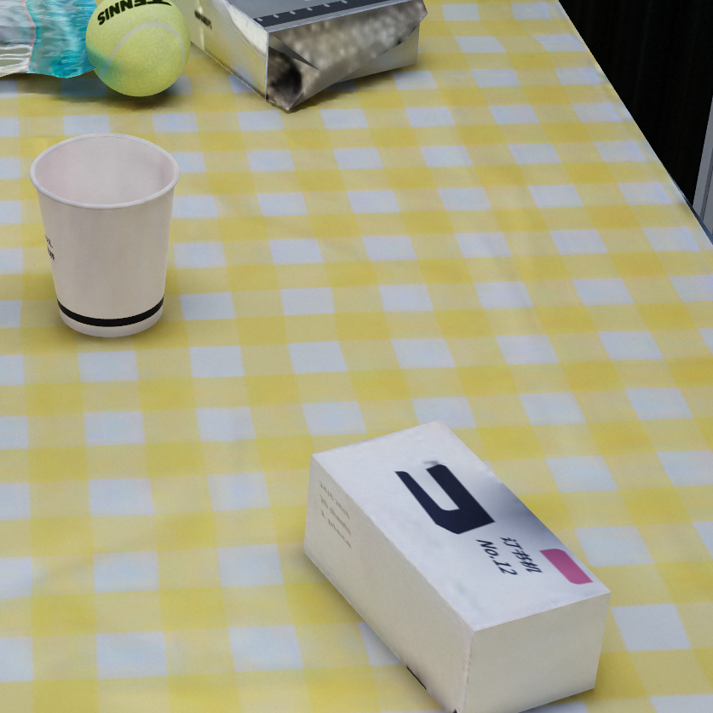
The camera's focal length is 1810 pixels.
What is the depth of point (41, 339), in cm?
93.8
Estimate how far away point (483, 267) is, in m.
1.010
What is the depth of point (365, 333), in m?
0.953
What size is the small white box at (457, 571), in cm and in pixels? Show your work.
Real size ≈ 14.4 cm
Edge pixels: (345, 445), (567, 696)
Size in the image = sqrt((567 - 345)^2 + (696 - 445)^2) = 335 px
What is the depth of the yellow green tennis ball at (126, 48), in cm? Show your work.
Real size ≈ 6.5 cm
Edge pixels: (86, 48), (190, 48)
Size in the image = 190 - 86 = 104 px
Depth = focal length * real size / size in the image = 1810 * 6.5 / 104 = 113.1 cm
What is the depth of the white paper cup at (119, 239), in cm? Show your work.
Real size ≈ 10.5 cm
Edge pixels: (95, 133), (140, 332)
Size in the image = sqrt((140 - 95)^2 + (332 - 133)^2) = 204 px
Depth = focal length * real size / size in the image = 1810 * 10.5 / 204 = 93.2 cm
